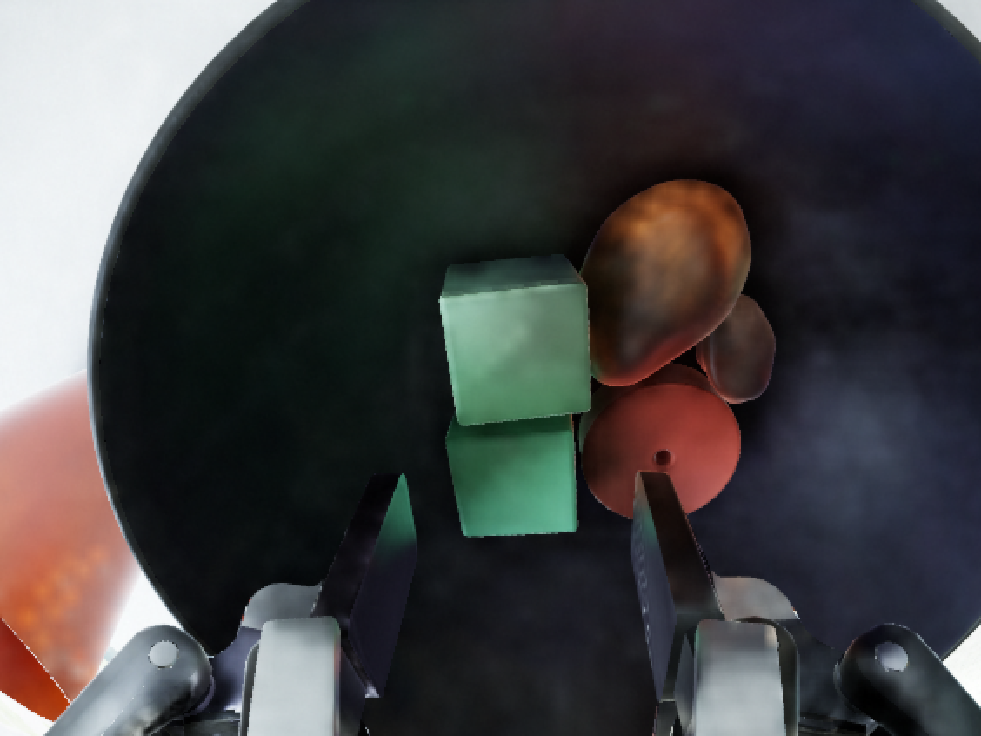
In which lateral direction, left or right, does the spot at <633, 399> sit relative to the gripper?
right
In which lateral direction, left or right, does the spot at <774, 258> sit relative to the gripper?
right
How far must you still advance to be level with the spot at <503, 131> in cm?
about 1.7 cm
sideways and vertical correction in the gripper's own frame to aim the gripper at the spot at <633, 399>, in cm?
right 2.3 cm; up 1.8 cm
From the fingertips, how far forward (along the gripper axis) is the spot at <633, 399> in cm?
about 1.6 cm
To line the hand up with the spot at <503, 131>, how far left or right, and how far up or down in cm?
left 0.3 cm; up 7.2 cm
